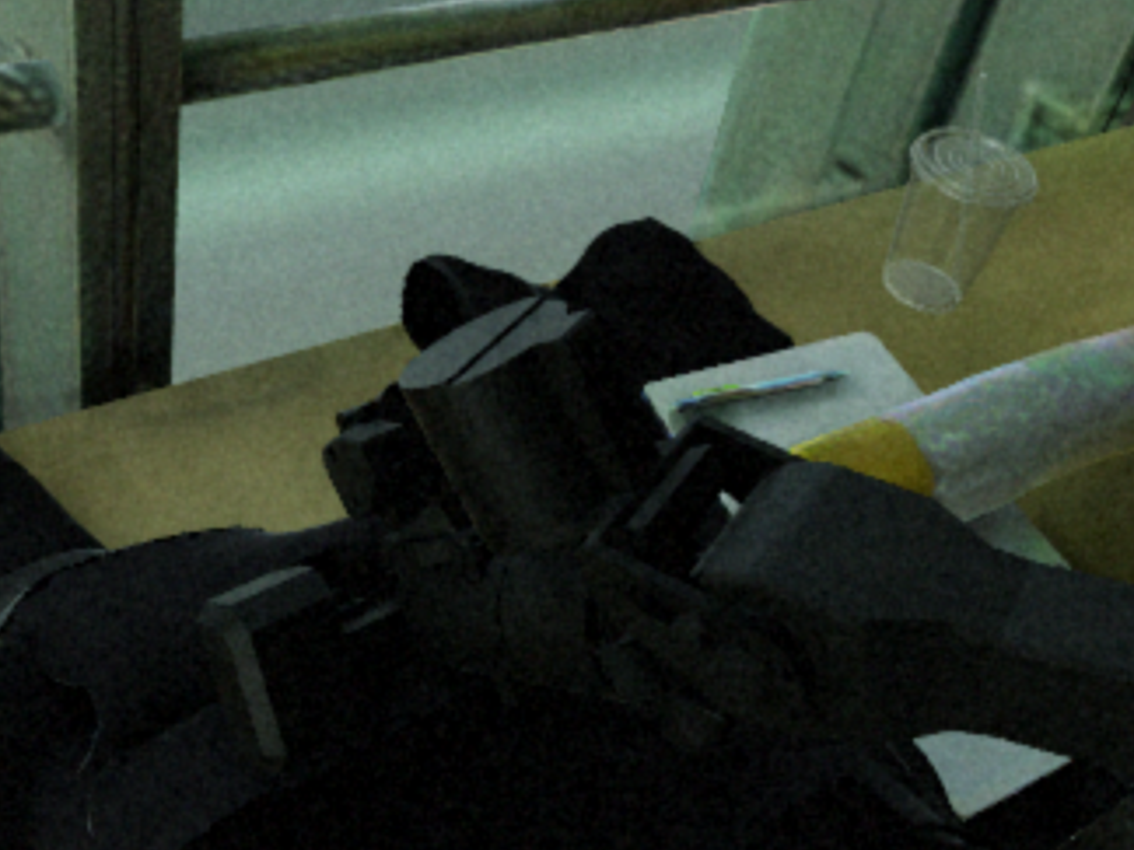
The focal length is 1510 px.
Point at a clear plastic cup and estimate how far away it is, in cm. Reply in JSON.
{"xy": [929, 264], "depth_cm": 110.0}
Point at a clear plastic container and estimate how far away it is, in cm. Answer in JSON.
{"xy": [943, 152], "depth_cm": 108.6}
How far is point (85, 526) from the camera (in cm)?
81.5
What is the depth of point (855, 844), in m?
0.652
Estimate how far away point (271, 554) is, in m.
0.618
